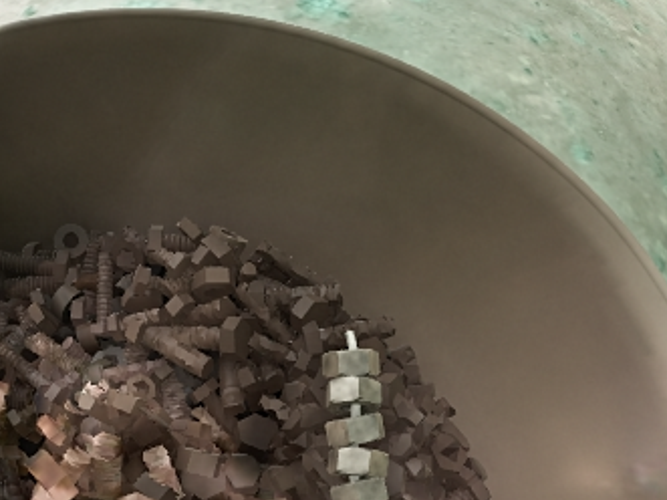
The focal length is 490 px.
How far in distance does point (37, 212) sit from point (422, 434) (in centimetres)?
16.1

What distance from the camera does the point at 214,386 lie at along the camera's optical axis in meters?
0.152

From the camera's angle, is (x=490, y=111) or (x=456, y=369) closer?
(x=490, y=111)

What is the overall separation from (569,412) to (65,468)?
0.163 meters

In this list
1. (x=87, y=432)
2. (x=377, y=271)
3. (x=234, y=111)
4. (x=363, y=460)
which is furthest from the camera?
(x=377, y=271)

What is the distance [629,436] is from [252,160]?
163 millimetres

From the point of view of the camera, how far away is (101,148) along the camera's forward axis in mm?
168

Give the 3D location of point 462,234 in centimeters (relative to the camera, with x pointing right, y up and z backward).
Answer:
(4.5, 0.5, -16.8)

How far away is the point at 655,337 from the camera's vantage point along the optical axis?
0.127 metres

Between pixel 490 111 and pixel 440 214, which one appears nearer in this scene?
pixel 490 111

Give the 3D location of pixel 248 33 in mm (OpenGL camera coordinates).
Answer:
(-27, 69, -147)

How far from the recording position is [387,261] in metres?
0.185

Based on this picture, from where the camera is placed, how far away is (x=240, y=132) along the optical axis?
17.2cm

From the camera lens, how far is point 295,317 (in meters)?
0.158

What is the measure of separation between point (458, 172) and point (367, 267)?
2.03 inches

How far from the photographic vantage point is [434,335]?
0.598ft

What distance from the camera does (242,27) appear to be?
146 millimetres
